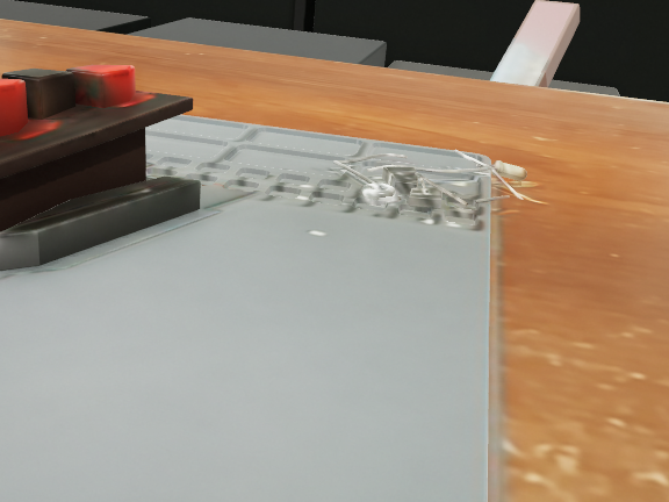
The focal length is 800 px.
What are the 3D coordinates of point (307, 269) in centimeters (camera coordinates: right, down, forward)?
(-0.5, 0.3, 15.0)

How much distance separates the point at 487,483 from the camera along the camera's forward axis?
9.8 centimetres

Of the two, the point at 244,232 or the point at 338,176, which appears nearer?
the point at 244,232

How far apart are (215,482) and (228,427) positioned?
1.1 cm

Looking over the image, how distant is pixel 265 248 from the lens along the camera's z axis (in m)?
0.158

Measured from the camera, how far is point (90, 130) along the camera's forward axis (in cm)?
15.3

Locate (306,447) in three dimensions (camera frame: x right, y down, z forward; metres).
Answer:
(-0.004, 0.025, 0.101)

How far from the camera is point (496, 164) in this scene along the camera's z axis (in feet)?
0.710

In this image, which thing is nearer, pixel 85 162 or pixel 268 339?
pixel 268 339

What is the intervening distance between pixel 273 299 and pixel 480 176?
0.096 m

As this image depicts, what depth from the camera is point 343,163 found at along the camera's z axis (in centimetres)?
21.2

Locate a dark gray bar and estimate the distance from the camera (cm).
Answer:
(48, 232), 13.9 cm

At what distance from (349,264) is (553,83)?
0.611 meters

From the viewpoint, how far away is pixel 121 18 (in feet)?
2.539

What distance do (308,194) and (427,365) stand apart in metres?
0.076

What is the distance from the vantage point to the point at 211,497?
91 mm

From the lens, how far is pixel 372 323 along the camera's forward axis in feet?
0.436

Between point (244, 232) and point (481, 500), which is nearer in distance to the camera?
point (481, 500)
